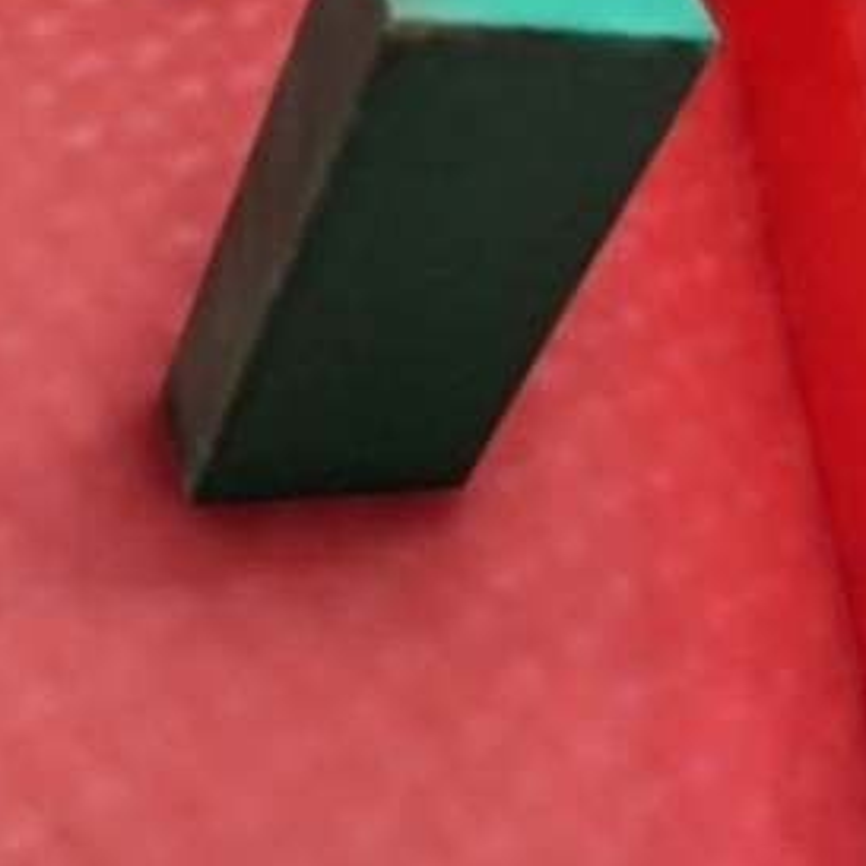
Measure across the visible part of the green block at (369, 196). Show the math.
Physical span ≈ 3.1 cm
Endpoints: (250, 151), (583, 277)
Apparent span = √((583 − 250)² + (277 − 151)²) = 356 px
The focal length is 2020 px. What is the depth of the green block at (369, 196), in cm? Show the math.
Distance from the camera = focal length × physical span / apparent span = 2020 × 3.1 / 356 = 17.6 cm
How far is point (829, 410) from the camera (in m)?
0.23
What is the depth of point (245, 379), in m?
0.17
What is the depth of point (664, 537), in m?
0.21
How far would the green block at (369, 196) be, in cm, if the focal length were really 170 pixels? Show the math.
Distance from the camera = focal length × physical span / apparent span = 170 × 3.1 / 356 = 1.5 cm
